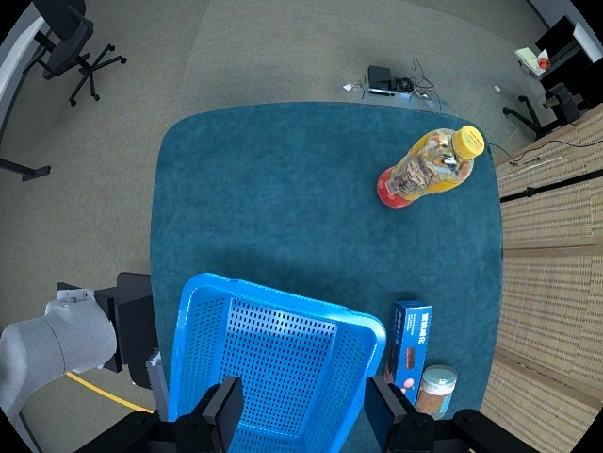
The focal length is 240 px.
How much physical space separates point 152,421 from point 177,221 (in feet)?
1.26

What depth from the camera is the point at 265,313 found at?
1.223 feet

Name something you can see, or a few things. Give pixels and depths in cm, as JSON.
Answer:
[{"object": "black case", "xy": [379, 75], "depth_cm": 119.0}, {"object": "blue cookie box", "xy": [402, 357], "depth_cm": 32.0}, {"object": "juice bottle", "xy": [410, 178], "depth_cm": 27.0}, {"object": "blue basket", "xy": [367, 327], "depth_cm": 27.5}]

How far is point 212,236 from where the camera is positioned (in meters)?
0.39

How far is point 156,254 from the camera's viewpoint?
38.4 cm

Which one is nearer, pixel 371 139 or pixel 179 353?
pixel 179 353

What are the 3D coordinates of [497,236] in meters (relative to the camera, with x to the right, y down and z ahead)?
(0.409, 0.021, 0.391)

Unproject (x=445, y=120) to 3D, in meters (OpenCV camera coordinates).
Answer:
(0.300, -0.222, 0.410)

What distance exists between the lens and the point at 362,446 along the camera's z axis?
0.35 meters

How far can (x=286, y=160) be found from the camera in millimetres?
399

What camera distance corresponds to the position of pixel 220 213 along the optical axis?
39.1 cm

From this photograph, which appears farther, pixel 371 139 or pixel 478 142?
pixel 371 139

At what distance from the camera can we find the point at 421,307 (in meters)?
0.33

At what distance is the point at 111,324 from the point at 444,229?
2.211ft

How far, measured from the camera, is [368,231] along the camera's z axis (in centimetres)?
39.0

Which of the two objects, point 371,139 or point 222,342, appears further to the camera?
point 371,139

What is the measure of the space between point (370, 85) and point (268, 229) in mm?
1219

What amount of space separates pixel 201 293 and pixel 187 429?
25.6cm
